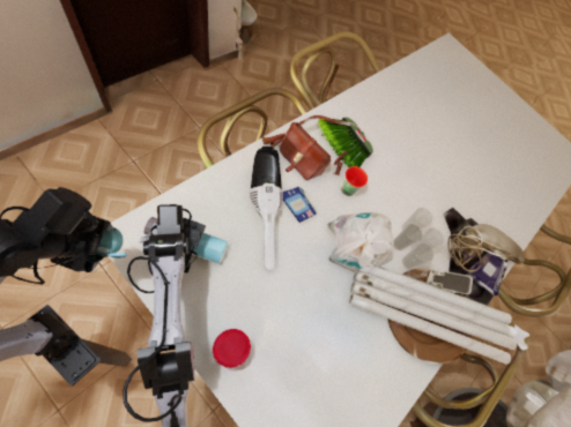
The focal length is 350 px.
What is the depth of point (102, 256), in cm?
75.5
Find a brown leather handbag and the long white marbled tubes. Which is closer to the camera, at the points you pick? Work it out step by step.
Brown leather handbag: pixel (310, 167), depth ≈ 126.9 cm
Long white marbled tubes: pixel (471, 346), depth ≈ 113.3 cm
Compare the depths: 113.3 < 126.9
Closer: long white marbled tubes
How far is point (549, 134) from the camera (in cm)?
180.8
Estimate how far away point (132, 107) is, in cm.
208.5
